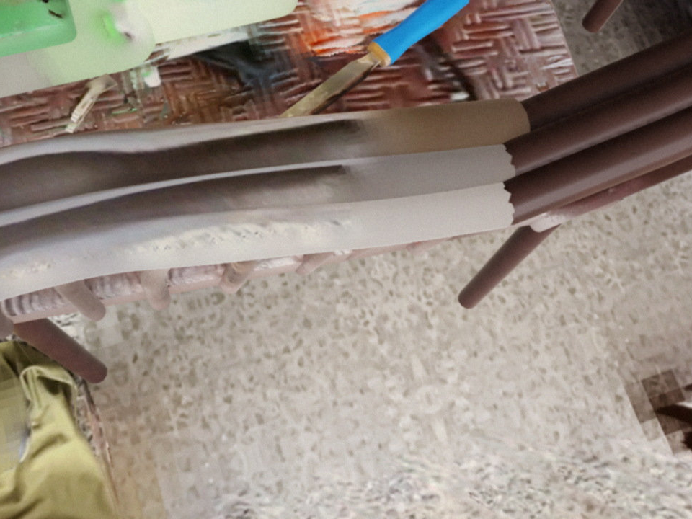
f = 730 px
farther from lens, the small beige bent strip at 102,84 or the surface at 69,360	the surface at 69,360
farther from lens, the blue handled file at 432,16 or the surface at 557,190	the blue handled file at 432,16
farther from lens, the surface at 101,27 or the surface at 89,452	the surface at 89,452
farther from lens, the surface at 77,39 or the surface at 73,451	the surface at 73,451
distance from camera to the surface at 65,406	801 millimeters
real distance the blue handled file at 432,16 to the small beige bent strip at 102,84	260 millimeters
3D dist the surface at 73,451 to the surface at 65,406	50 millimeters
